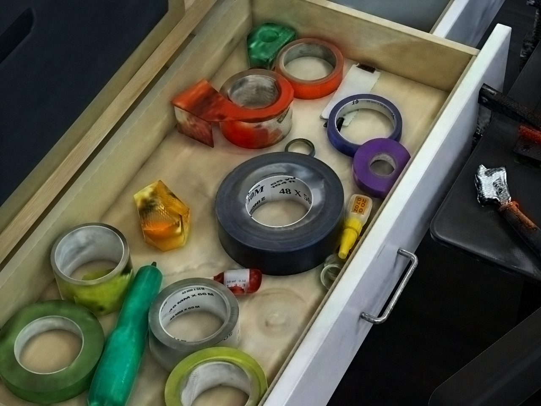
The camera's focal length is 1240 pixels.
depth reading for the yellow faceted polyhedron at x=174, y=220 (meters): 1.44
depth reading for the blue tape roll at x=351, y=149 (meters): 1.54
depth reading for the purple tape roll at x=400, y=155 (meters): 1.51
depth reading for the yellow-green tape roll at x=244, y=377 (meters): 1.31
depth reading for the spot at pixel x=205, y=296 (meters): 1.39
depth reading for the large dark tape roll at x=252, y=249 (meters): 1.41
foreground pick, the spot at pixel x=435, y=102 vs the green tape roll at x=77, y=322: green tape roll at x=77, y=322
